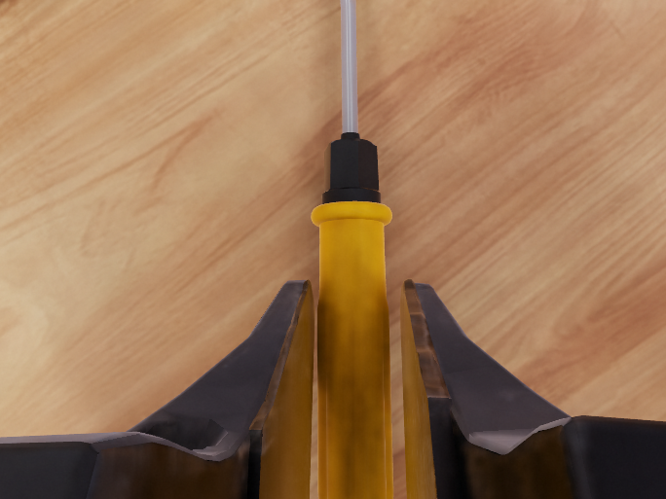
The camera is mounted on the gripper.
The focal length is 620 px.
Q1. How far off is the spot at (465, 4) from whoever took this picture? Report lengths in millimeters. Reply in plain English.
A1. From where the picture was taken, the spot at (465, 4) is about 185 millimetres away.

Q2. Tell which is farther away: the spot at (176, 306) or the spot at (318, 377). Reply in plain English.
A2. Between the spot at (318, 377) and the spot at (176, 306), the one that lies farther from the camera is the spot at (176, 306).

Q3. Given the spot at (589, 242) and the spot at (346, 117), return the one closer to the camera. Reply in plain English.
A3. In this photo, of the spot at (589, 242) and the spot at (346, 117), the one closer to the camera is the spot at (346, 117).

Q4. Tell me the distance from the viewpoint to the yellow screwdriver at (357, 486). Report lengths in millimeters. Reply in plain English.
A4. Seen from the camera, the yellow screwdriver at (357, 486) lies at a depth of 136 millimetres.

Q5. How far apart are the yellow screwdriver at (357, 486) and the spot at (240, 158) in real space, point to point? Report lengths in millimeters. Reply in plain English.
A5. The estimated distance from the spot at (240, 158) to the yellow screwdriver at (357, 486) is 98 millimetres.

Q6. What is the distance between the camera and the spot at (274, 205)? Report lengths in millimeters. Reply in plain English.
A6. The depth at the spot at (274, 205) is 186 millimetres.

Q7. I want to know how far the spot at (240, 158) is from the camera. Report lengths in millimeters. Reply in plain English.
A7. The spot at (240, 158) lies at roughly 185 millimetres from the camera.

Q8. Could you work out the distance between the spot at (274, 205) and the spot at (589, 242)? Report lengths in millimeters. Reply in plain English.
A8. Measured in 3D, the distance from the spot at (274, 205) to the spot at (589, 242) is 96 millimetres.

